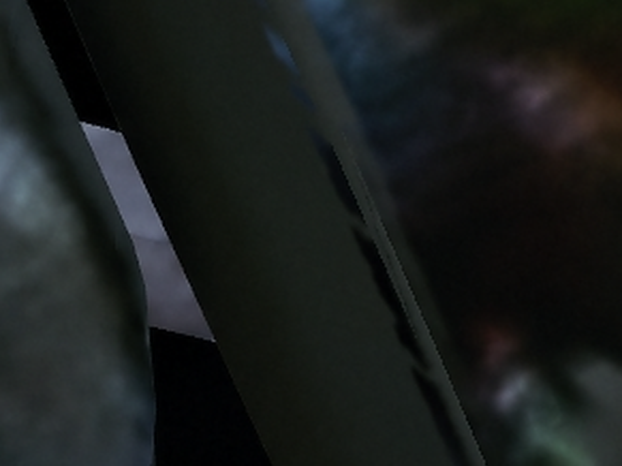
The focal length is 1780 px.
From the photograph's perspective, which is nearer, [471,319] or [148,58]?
[471,319]

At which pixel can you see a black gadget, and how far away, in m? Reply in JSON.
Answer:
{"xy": [522, 161], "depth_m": 0.148}

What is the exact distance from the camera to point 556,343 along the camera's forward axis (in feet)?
0.48

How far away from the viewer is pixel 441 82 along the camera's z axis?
0.15 m

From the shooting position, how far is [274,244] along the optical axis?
0.16 meters

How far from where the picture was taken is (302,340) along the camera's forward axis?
16.5 cm

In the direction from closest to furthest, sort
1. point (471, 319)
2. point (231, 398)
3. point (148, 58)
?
point (471, 319), point (148, 58), point (231, 398)

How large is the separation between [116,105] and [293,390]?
3.4 centimetres

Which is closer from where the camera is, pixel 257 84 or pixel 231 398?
pixel 257 84

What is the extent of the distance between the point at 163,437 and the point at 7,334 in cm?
10.7

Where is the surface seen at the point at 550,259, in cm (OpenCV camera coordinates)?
(2.0, 0.2, 14.8)

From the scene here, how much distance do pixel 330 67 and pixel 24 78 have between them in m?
0.03

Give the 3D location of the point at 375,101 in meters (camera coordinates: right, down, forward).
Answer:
(0.005, -0.011, 0.147)

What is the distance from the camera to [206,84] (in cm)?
16.1

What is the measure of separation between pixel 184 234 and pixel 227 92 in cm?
2.3

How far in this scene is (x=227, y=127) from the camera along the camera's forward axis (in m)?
0.16

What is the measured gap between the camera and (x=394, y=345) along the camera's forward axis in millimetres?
151

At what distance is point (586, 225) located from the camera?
148 mm
